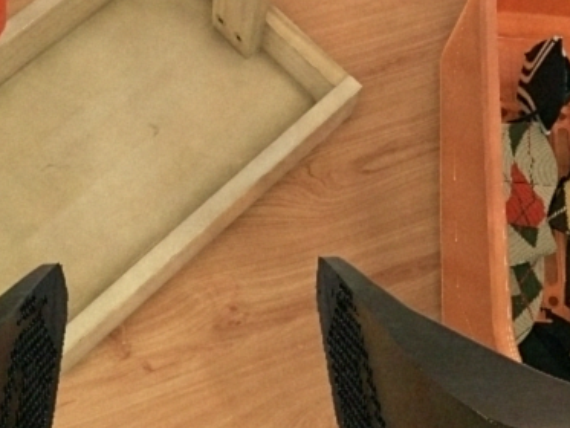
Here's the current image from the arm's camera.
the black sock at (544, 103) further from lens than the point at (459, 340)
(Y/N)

Y

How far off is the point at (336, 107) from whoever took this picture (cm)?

Depth: 58.3cm.

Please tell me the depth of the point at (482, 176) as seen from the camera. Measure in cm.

Around 49.3cm.

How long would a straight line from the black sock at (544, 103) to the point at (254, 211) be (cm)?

Looks like 24.5cm.

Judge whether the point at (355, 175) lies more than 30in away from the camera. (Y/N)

N

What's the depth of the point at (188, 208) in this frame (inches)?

23.5in, roughly.

